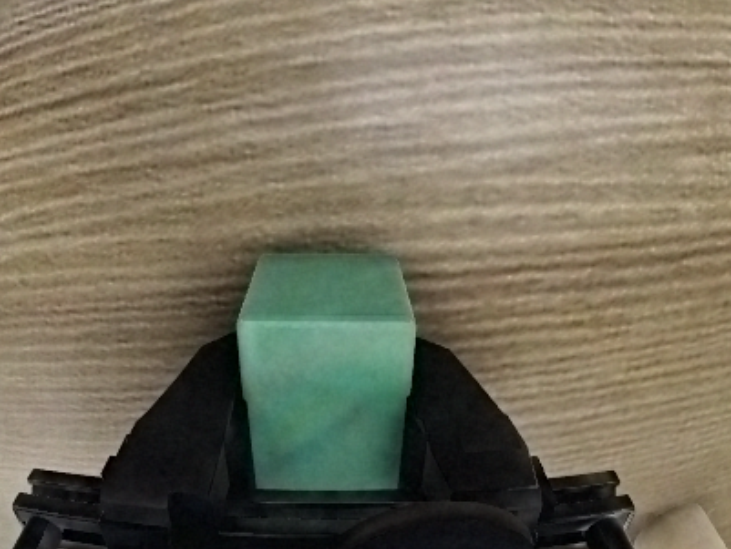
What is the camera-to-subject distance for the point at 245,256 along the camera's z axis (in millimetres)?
113

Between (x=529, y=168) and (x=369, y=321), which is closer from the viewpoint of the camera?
(x=369, y=321)

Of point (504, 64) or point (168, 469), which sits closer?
point (168, 469)

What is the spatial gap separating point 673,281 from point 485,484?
0.276 feet

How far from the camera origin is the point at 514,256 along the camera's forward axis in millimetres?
116

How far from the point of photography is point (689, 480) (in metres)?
0.152

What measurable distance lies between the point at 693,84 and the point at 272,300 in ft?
0.333

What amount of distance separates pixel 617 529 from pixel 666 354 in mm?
73

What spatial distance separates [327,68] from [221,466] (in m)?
0.073

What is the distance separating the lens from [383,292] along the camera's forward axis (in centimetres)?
9.4

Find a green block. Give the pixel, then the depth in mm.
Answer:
(292, 351), 87 mm

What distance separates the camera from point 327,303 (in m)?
0.090

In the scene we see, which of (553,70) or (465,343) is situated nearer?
(553,70)

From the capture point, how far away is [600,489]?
0.267 ft

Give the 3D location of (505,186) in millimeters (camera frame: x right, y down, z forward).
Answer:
(29, -18, 110)

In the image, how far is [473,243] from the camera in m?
0.114

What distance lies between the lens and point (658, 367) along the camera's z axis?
13.1 cm

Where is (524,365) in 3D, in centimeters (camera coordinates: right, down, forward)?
(3.9, 2.2, 12.8)
